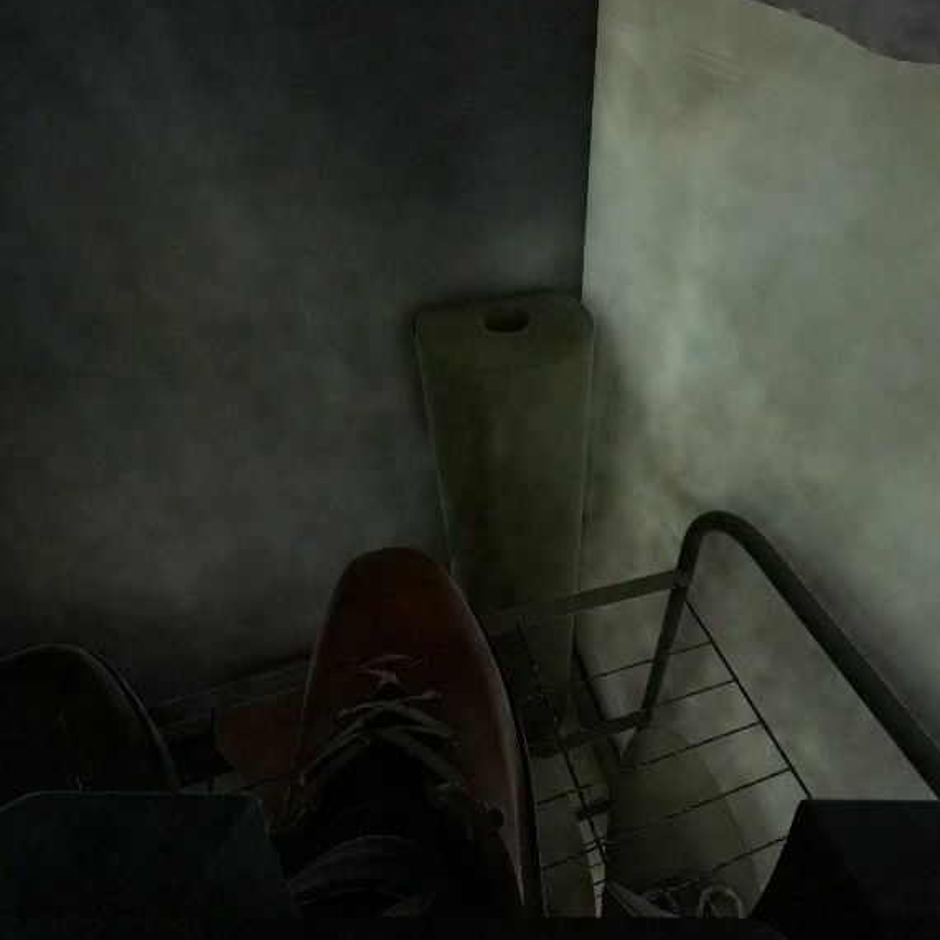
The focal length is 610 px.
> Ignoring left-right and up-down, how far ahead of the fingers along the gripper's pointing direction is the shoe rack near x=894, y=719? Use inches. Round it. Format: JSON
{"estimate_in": 4}
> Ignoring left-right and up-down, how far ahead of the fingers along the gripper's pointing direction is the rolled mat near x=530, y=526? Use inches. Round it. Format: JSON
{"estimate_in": 16}
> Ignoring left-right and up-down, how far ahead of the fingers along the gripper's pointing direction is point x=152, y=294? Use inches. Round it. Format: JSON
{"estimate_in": 13}
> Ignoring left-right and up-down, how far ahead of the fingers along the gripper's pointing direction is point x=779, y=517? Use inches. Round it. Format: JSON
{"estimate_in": 8}
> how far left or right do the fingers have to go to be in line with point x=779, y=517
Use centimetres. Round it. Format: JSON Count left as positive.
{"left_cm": -13}
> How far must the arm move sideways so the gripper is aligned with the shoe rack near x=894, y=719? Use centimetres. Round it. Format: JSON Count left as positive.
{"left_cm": -15}
